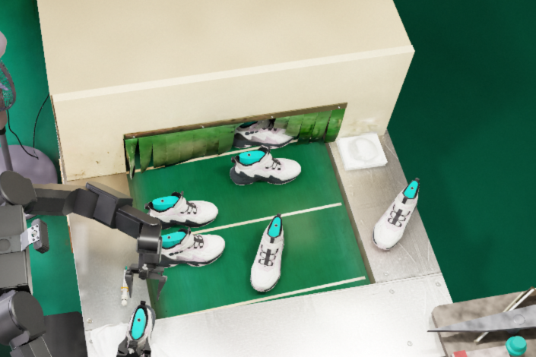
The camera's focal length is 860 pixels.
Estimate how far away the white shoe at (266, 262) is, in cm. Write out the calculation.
Real size: about 25.8 cm
Opposite edges: (263, 291), (272, 218)
Apparent size = sqrt((272 - 263)^2 + (291 - 218)^2) = 74 px
Distance from the camera = focal length * real size / apparent size = 860 * 25.8 / 74 = 299.8 cm
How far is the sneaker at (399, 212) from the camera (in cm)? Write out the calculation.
Real size: about 26.6 cm
Opposite edges: (377, 246), (419, 184)
Apparent size = sqrt((419 - 377)^2 + (246 - 184)^2) = 75 px
Distance from the camera = focal length * real size / apparent size = 860 * 26.6 / 75 = 305.0 cm
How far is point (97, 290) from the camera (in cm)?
297.4
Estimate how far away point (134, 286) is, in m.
2.978
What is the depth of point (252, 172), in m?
3.146
